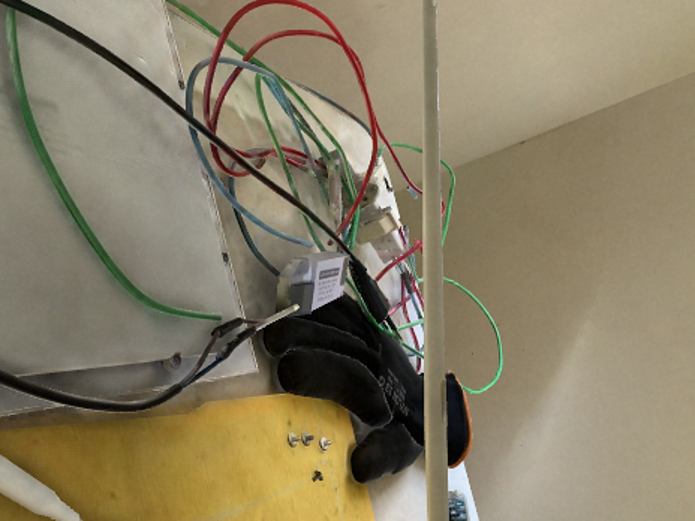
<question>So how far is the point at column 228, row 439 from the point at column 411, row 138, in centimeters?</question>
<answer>Around 78.6 cm.</answer>
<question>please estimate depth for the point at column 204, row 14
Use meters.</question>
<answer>Around 0.642 m.</answer>
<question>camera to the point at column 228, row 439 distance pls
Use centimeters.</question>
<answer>Around 32.6 cm.</answer>
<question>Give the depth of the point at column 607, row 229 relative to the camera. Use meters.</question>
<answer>Around 1.085 m.</answer>
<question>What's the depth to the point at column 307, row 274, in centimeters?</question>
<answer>Around 39.0 cm.</answer>
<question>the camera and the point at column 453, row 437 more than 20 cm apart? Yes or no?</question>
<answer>Yes.</answer>
